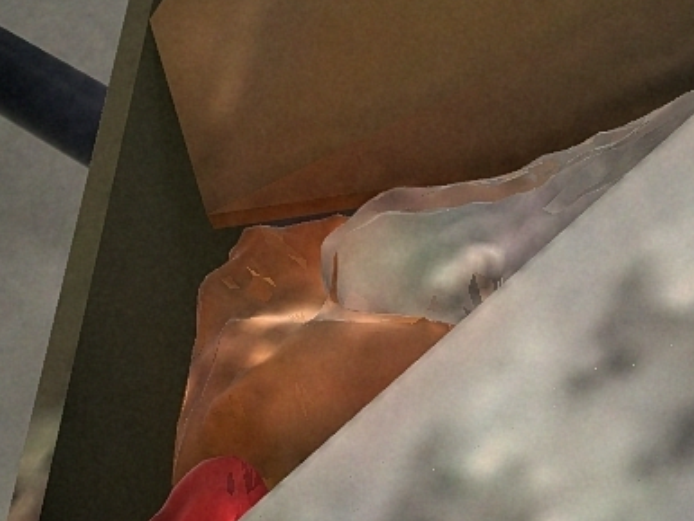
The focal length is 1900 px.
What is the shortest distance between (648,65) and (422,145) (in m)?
0.045

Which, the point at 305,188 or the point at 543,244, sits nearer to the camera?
the point at 543,244

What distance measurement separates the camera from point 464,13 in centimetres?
36.1

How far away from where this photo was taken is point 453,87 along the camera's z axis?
1.175 ft

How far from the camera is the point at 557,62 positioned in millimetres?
353

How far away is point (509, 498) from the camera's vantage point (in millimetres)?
288

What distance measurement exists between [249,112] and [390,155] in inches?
1.21

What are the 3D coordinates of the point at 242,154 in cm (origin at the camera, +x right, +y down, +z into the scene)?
(-2.0, -2.1, 37.1)

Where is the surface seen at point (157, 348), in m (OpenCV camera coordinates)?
(-0.036, 0.017, 0.360)

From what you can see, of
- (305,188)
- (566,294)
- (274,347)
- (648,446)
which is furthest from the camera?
(305,188)

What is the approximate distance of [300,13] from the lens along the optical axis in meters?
0.374

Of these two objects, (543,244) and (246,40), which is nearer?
(543,244)

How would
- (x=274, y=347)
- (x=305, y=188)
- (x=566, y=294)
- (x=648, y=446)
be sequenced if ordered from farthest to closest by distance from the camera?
(x=305, y=188), (x=274, y=347), (x=566, y=294), (x=648, y=446)

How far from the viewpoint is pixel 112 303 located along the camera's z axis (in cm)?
34.4

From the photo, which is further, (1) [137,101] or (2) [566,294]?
(1) [137,101]

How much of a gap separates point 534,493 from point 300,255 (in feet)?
0.288

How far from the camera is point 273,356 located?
33.0 centimetres

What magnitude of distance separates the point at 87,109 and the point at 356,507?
1.477 feet

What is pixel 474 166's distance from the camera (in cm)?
36.0

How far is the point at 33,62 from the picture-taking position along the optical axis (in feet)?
2.459

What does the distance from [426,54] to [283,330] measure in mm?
64

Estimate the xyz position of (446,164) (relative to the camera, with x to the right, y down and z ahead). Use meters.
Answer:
(0.019, -0.018, 0.360)

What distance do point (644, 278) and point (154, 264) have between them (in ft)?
0.336
